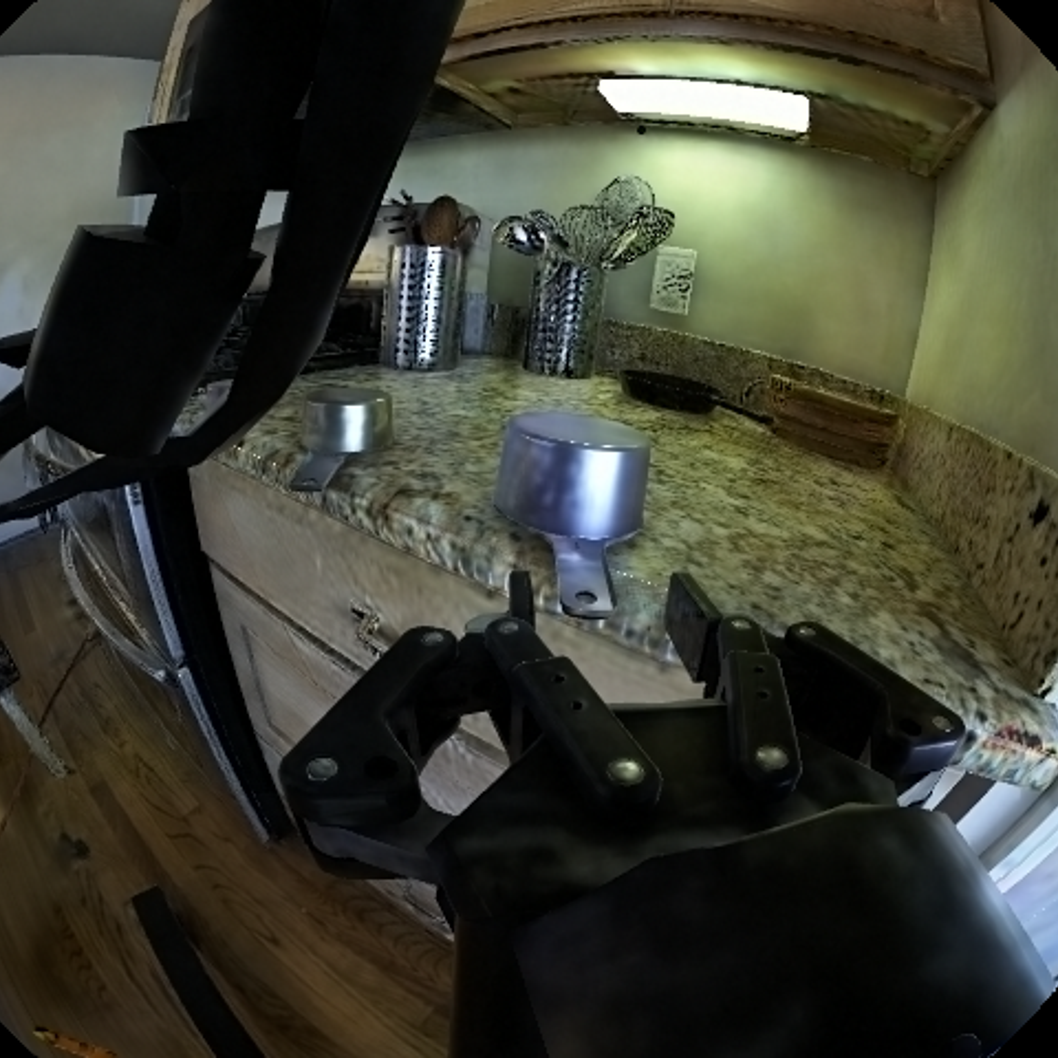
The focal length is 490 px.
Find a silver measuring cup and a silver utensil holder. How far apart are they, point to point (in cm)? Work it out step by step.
Silver measuring cup: at (558, 457), depth ≈ 22.6 cm
Silver utensil holder: at (448, 347), depth ≈ 65.4 cm
Difference across the image ≈ 24.9 cm
Depth difference = 65.4 - 22.6 = 42.8 cm
Distance = √(difference across the image² + depth difference²) = √(24.9² + 42.8²) = 49.5 cm
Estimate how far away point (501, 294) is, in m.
0.89
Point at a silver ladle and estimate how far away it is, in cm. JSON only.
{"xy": [527, 232], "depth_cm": 54.7}
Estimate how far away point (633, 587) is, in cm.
21.3
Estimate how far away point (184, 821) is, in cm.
79.3
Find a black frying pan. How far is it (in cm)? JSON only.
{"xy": [713, 397], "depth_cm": 58.0}
